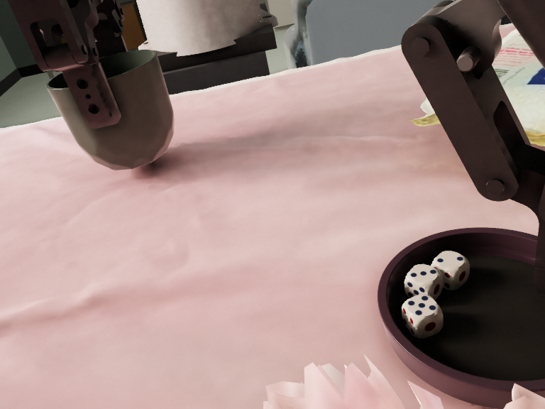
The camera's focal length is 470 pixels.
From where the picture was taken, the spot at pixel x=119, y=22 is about 35.3 cm away.
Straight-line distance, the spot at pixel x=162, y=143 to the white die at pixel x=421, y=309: 22.7 cm.
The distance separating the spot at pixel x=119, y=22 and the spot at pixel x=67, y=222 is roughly 15.2 cm.
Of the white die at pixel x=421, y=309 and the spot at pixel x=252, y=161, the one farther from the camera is the spot at pixel x=252, y=161.
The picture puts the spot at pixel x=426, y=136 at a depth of 31.7 cm.
